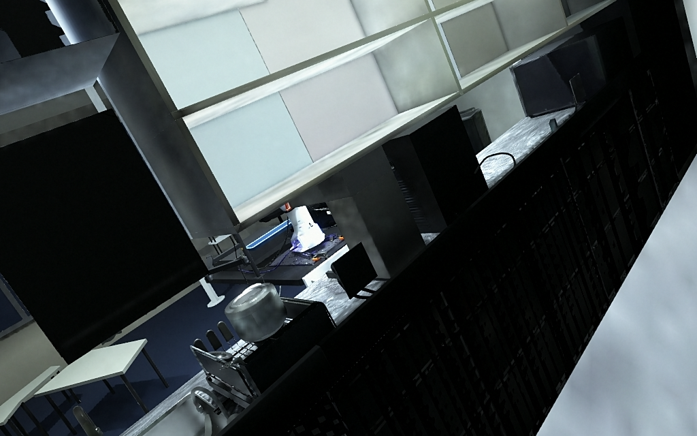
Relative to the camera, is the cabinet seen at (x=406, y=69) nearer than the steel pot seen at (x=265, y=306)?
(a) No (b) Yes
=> (a)
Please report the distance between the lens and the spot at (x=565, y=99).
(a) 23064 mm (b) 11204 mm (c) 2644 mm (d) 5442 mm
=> (c)
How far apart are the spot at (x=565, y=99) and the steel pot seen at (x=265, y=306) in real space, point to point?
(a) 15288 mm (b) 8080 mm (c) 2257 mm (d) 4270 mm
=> (c)
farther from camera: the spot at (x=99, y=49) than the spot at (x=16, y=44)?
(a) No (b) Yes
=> (b)
